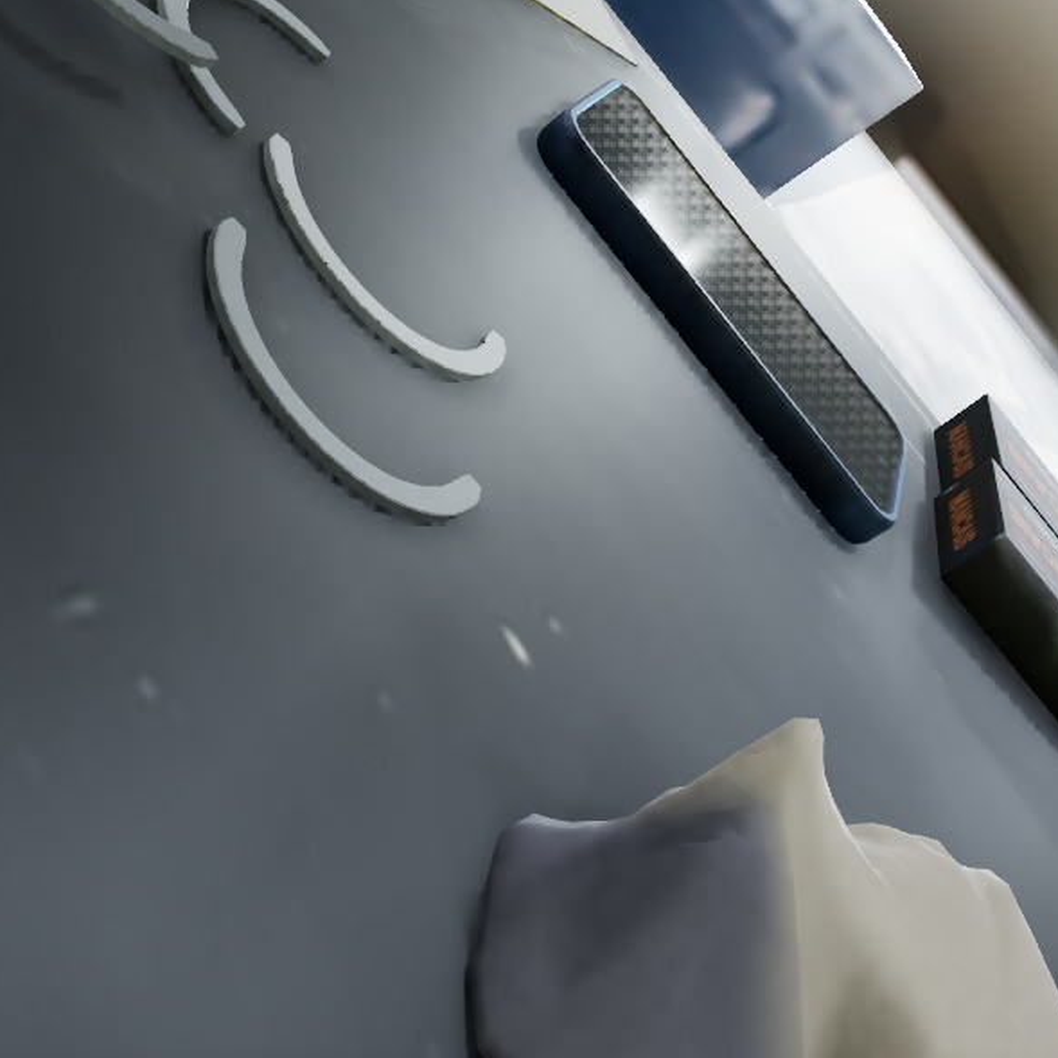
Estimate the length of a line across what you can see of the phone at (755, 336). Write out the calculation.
Actual size ≈ 15.9 cm
Opposite edges: (571, 104), (898, 516)
Size in the image = √((898 - 571)² + (516 - 104)²) = 526 px
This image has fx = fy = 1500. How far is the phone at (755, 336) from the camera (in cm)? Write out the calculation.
Distance from the camera = focal length × actual size / size in the image = 1500 × 15.9 / 526 = 45.3 cm
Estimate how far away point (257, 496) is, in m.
0.237
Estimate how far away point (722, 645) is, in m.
0.340
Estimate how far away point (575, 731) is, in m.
0.269
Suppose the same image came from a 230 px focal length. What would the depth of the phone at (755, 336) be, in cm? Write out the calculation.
Distance from the camera = focal length × actual size / size in the image = 230 × 15.9 / 526 = 7.0 cm
